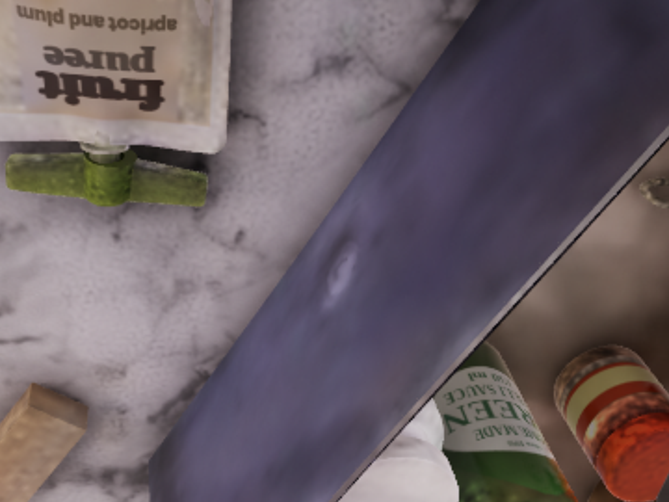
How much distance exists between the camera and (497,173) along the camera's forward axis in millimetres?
225

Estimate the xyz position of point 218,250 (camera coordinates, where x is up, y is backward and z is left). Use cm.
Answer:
(0.0, -31.0, 4.3)

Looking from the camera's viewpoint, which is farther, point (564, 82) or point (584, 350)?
point (584, 350)

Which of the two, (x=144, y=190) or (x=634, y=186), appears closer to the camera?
(x=144, y=190)

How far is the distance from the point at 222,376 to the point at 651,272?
0.18m

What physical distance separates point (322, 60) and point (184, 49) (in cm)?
5.0

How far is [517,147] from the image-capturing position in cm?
22.2

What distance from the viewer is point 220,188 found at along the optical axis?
0.30 metres

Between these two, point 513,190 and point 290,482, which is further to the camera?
point 290,482

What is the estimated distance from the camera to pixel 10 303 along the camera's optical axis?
305mm

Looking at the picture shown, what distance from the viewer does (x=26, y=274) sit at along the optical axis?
30.0 centimetres

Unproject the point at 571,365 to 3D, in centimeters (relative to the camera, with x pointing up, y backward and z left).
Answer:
(-5.0, -36.2, -10.3)

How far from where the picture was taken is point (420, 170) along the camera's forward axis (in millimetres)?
262

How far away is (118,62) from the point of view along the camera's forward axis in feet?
0.81

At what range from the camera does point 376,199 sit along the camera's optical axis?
0.28m

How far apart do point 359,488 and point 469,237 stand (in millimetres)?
85

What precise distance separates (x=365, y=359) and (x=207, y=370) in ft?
0.39
